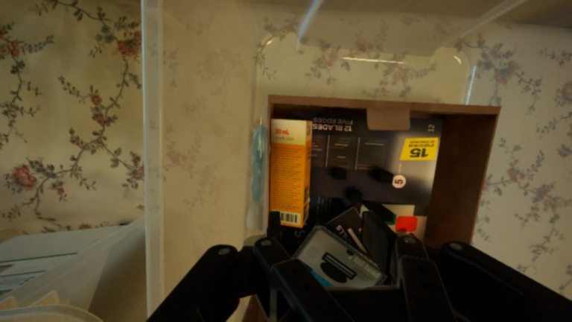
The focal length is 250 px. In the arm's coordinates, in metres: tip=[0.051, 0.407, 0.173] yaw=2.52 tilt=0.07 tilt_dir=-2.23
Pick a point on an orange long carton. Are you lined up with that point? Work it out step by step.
Orange long carton: at (291, 182)
Spot straight below the gripper: (298, 178)
Offset right in the image ≈ -0.008 m
Offset up in the image ≈ -0.006 m
Image right, in the arm's axes = (cos(yaw), sin(yaw)) = (cos(2.52), sin(2.52)) = (-0.813, 0.582)
Image up, in the arm's axes = (-sin(yaw), cos(yaw)) = (-0.582, -0.813)
Move = offset right * image right + offset up * image up = -0.008 * (-0.813, 0.582) + (-0.006) * (-0.582, -0.813) = (0.010, 0.000) m
Target = tip + move = (0.051, 0.407) + (0.010, 0.000) = (0.061, 0.407) m
Distance to move = sqrt(0.010^2 + 0.000^2) = 0.010 m
Lined up (within 0.02 m)? 0.010 < 0.02, so yes
